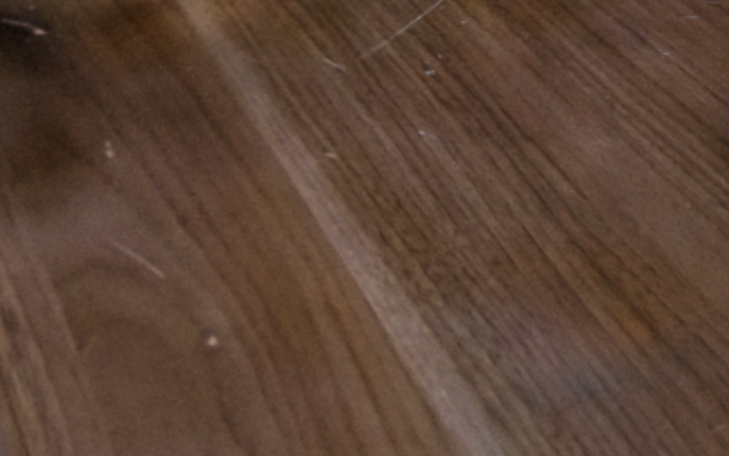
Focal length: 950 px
1. In the actual world, the spot at <101, 7> is how far from the spot at <301, 6>?
That's roughly 7.7cm.
2. Need depth of the spot at <101, 7> from the camera.
About 38.7cm.
3. Please determine how far apart the spot at <618, 213> and the spot at <73, 210> are.
Looks like 17.2cm.
4. Kindly provide the distance between the spot at <400, 414> and the spot at <363, 212>.
~7.7cm
5. Camera-to-spot at <363, 212> range?
Looks like 30.3cm.
6. Tell me the distance from the viewpoint to the spot at <284, 416>.
About 25.2cm.
7. At what distance from the camera does the spot at <301, 6> appear?
38.4cm, roughly.
8. What's the distance to the spot at <73, 210> from the camera position?
Looks like 31.0cm.
